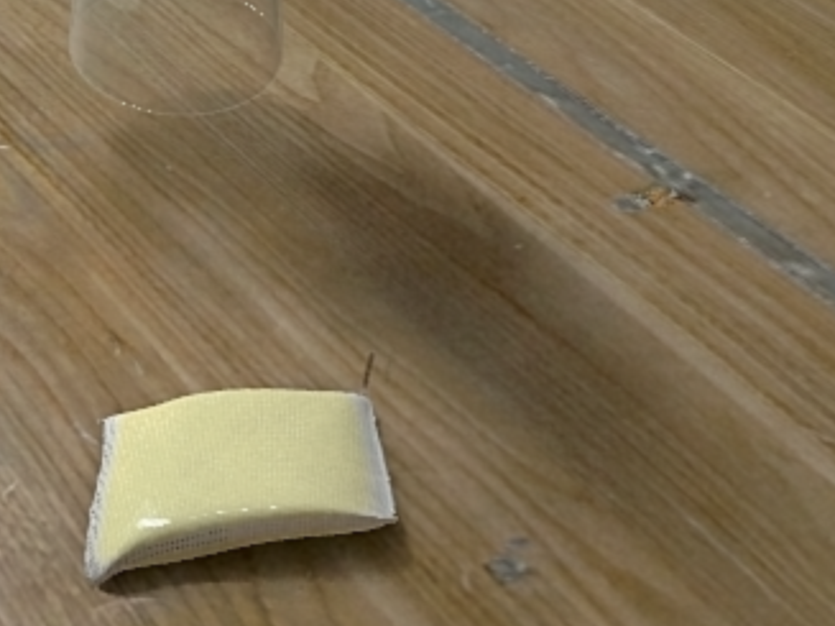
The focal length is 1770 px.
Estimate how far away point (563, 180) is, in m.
0.793
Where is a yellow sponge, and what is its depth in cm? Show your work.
Pixel: (289, 471)
Opposite edges: (94, 499), (380, 442)
Apparent span = √((380 − 94)² + (499 − 442)²) = 292 px
Real span ≈ 10.3 cm
Distance = focal length × real span ÷ apparent span = 1770 × 10.3 ÷ 292 = 62.4 cm
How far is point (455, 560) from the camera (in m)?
0.602
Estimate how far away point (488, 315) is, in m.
0.711
